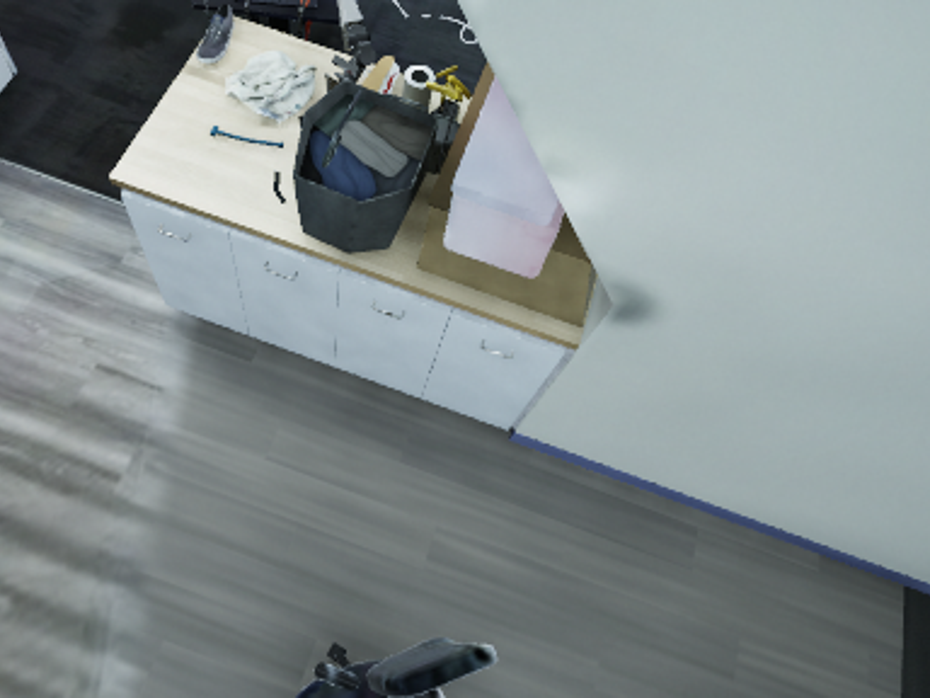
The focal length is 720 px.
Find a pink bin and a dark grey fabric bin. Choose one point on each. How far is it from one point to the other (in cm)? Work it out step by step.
Pink bin: pixel (488, 238), depth: about 175.0 cm
Dark grey fabric bin: pixel (349, 161), depth: about 205.9 cm
Offset in the image plane: about 45.1 cm
Depth offset = 205.9 - 175.0 = 30.9 cm
Distance = sqrt(offset in the image plane^2 + depth offset^2) = sqrt(45.1^2 + 30.9^2) = 54.7 cm
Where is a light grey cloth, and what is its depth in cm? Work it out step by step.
Pixel: (274, 73)
Edge pixels: (242, 69), (309, 100)
Size in pixels = sqrt((309 - 242)^2 + (100 - 69)^2) = 74 px
True size: about 25.8 cm
Depth = focal length * true size / size in pixels = 720 * 25.8 / 74 = 251.0 cm
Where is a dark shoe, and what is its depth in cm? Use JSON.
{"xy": [219, 23], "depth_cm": 248.3}
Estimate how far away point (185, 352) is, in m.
2.97
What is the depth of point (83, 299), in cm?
302.0
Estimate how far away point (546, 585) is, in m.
2.73
